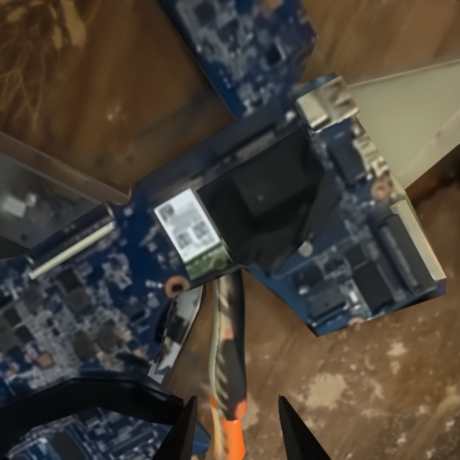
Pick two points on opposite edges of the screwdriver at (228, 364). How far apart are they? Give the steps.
Physical span ≈ 1.4 cm
Endpoints: (208, 365), (245, 364)
Span in pixels = √((245 − 208)² + (365 − 364)²) = 37 px
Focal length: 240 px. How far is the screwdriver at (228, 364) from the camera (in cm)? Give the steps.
Depth = focal length × physical span ÷ span in pixels = 240 × 1.4 ÷ 37 = 9.1 cm
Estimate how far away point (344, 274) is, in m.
0.08
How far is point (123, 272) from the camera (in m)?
0.08
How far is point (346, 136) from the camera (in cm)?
7.8
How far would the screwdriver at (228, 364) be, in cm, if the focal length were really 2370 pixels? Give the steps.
Depth = focal length × physical span ÷ span in pixels = 2370 × 1.4 ÷ 37 = 89.7 cm
